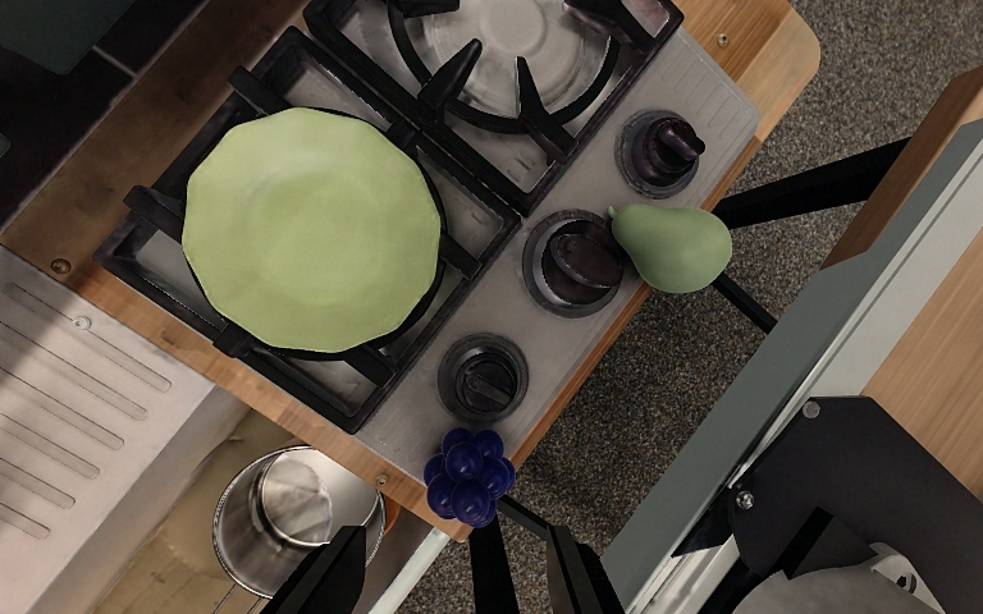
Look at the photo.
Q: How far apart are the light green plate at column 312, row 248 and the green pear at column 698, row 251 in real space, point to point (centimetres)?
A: 16.7 centimetres
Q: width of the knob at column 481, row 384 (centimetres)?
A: 3.5 centimetres
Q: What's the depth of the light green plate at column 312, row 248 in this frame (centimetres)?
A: 13.6 centimetres
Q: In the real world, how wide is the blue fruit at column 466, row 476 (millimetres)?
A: 38 millimetres
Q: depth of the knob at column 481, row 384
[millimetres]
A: 150 millimetres
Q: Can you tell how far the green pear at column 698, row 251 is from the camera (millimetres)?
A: 141 millimetres
